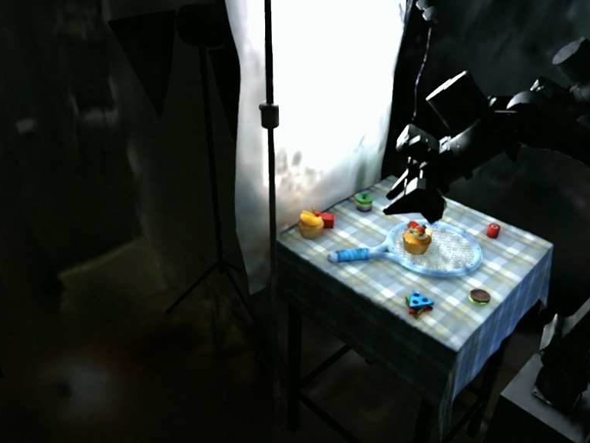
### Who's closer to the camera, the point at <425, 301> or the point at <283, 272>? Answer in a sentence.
Out of the point at <425, 301> and the point at <283, 272>, closest to the camera is the point at <425, 301>.

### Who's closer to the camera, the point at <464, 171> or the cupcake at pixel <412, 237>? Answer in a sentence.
Out of the point at <464, 171> and the cupcake at pixel <412, 237>, closest to the camera is the point at <464, 171>.

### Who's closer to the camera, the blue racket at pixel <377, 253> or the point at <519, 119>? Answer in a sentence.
Out of the blue racket at pixel <377, 253> and the point at <519, 119>, closest to the camera is the point at <519, 119>.

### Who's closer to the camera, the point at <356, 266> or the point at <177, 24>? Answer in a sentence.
Out of the point at <356, 266> and the point at <177, 24>, closest to the camera is the point at <356, 266>.

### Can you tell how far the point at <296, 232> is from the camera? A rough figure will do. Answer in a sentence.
The distance between the lens and the point at <296, 232> is 4 ft.

